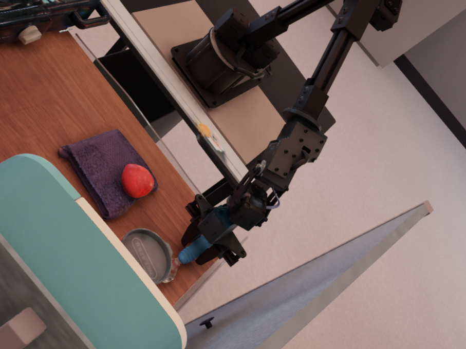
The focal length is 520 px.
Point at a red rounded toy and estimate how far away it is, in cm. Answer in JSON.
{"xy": [137, 175], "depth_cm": 65.3}
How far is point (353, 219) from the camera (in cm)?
259.6
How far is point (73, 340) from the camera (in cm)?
34.8
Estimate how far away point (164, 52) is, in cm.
89.1
